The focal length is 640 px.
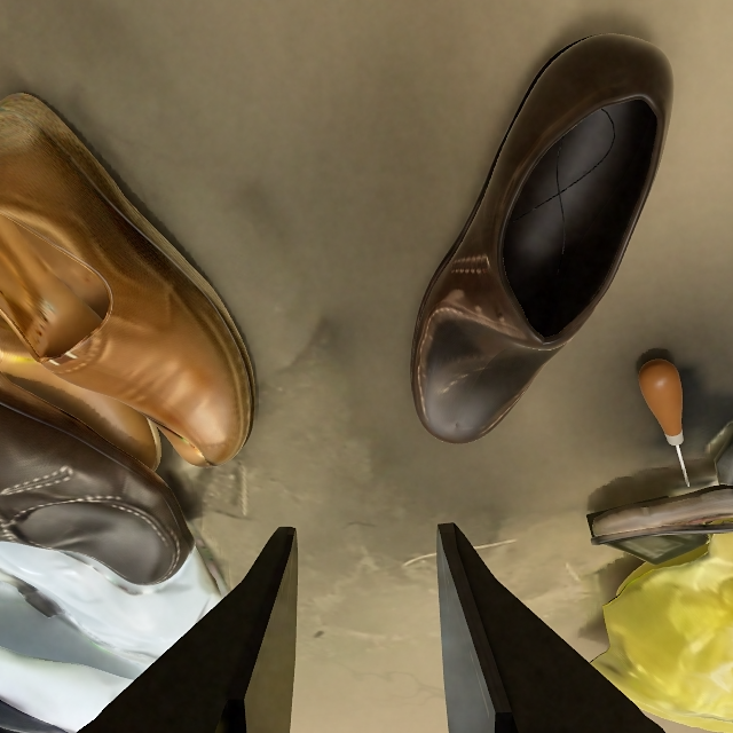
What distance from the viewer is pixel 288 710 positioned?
0.143 metres

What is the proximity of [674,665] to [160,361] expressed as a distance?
0.460 metres

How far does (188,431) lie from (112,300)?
125mm

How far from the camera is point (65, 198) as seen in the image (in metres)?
0.360

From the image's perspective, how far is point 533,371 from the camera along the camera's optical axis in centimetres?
42.0

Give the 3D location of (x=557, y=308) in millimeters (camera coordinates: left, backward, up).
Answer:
(-124, -416, 38)

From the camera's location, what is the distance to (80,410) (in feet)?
1.555

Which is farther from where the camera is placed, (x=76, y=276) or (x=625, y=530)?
(x=625, y=530)

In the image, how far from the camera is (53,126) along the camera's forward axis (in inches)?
14.76

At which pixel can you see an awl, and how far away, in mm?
(664, 399), 433 mm

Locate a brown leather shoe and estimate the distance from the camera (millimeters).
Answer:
[470,306], 366 millimeters

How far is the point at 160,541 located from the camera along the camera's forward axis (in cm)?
49.9

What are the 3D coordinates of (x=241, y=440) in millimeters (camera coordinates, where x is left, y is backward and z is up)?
(92, -468, -54)

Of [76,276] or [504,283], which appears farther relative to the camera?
[76,276]

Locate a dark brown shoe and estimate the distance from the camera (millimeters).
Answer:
[41,448], 430 millimeters

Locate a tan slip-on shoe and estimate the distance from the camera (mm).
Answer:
[143, 296], 387 mm

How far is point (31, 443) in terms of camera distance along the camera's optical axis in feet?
1.397

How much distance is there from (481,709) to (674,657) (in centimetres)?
49.1

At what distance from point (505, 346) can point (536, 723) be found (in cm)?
29.9

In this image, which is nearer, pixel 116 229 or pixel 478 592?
pixel 478 592

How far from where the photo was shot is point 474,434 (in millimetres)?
446
